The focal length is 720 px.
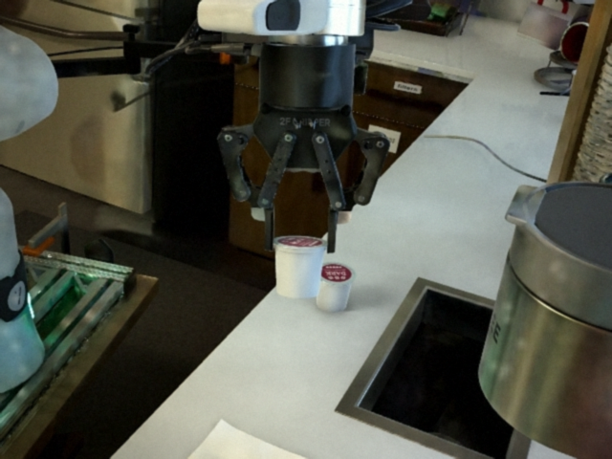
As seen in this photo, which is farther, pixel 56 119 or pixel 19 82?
pixel 56 119

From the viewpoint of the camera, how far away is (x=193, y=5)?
90.56 inches

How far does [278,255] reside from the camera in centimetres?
61.2

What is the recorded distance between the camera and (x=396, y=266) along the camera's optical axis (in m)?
0.979

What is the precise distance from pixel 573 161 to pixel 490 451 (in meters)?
0.410

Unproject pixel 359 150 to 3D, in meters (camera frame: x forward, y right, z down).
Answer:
(2.189, 0.161, -0.240)

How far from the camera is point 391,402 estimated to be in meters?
1.062

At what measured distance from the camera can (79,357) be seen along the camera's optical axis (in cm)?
96.3

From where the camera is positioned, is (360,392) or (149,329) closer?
(360,392)

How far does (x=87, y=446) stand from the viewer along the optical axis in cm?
177.7

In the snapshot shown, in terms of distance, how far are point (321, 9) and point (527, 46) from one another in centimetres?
177.1

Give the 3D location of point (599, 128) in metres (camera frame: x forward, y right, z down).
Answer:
(0.846, 0.344, -0.118)

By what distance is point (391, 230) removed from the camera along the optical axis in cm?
106.5

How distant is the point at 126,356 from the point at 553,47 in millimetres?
1423

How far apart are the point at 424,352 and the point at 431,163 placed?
0.415 m

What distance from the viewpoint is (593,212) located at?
423 millimetres

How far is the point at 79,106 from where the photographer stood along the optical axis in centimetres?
233.3

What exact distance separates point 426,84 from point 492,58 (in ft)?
0.619

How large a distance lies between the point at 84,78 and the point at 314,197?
2.685 feet

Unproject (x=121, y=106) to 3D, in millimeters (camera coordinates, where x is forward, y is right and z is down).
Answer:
(2265, -578, -386)

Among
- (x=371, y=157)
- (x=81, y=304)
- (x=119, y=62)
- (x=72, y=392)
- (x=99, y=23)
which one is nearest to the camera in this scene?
(x=371, y=157)

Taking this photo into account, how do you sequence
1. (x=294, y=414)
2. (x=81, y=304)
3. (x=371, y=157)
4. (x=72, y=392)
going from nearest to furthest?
(x=371, y=157) → (x=294, y=414) → (x=72, y=392) → (x=81, y=304)

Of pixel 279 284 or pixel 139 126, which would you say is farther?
pixel 139 126
